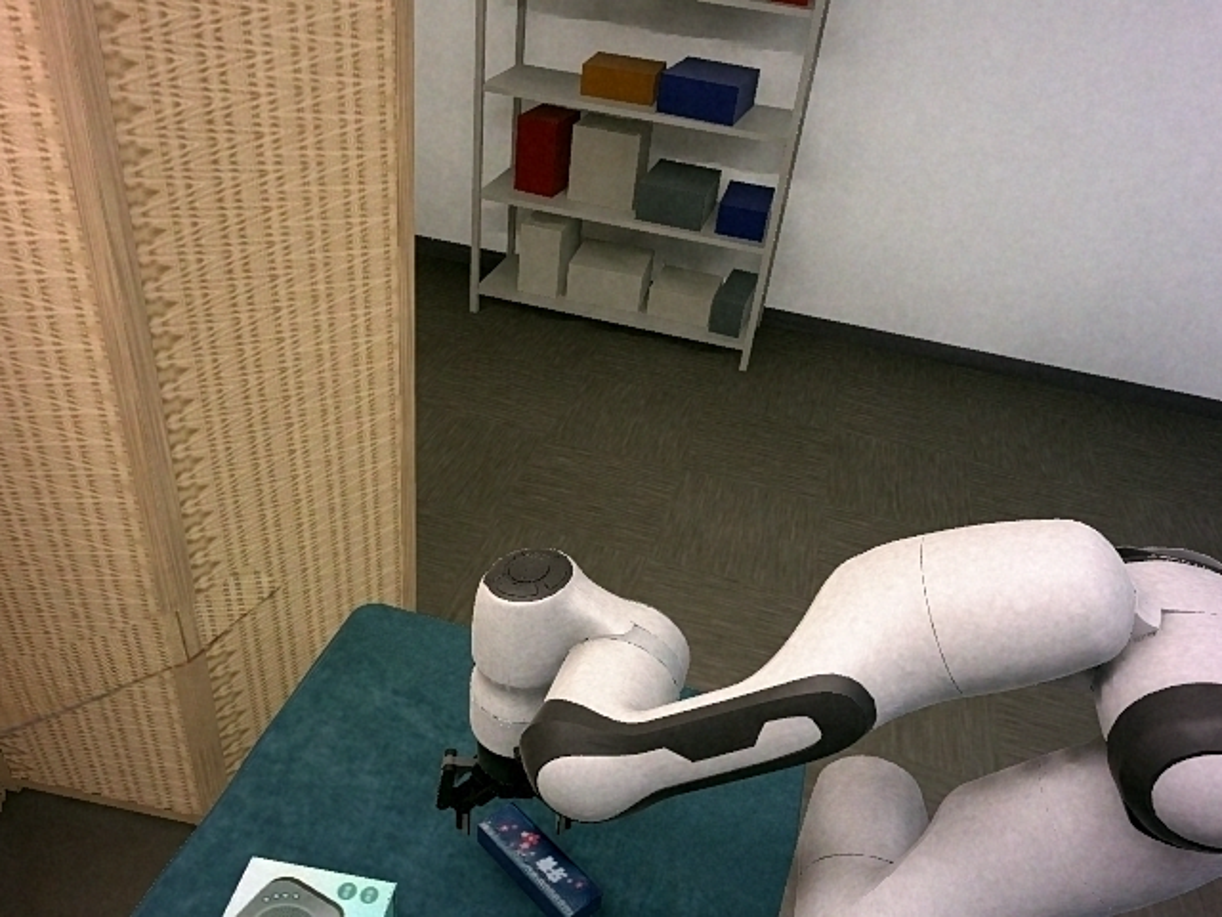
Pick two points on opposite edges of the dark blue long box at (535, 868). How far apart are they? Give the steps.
True size ≈ 6.2 cm
Edge pixels: (518, 886), (557, 847)
Apparent size = √((557 - 518)² + (886 - 847)²) = 55 px
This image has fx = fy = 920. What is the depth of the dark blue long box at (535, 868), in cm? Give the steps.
Distance from the camera = focal length · true size / apparent size = 920 · 6.2 / 55 = 103.7 cm
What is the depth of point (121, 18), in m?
1.114
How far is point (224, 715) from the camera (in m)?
1.761
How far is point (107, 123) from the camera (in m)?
1.151
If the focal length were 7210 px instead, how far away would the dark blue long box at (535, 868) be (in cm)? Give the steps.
Distance from the camera = focal length · true size / apparent size = 7210 · 6.2 / 55 = 812.8 cm
